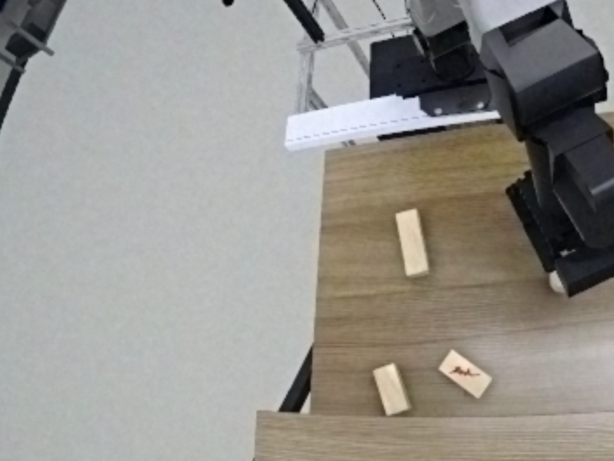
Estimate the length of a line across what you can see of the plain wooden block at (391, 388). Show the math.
True size: about 6.1 cm
Edge pixels: (384, 366), (399, 412)
Size in the image = sqrt((399 - 384)^2 + (412 - 366)^2) = 48 px
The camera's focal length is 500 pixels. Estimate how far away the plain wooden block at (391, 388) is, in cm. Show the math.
Depth = focal length * true size / size in the image = 500 * 6.1 / 48 = 63.5 cm
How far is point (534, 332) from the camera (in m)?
0.568
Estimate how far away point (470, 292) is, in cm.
61.6
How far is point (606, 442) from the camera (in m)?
0.387
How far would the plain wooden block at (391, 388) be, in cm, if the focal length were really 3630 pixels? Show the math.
Depth = focal length * true size / size in the image = 3630 * 6.1 / 48 = 461.3 cm
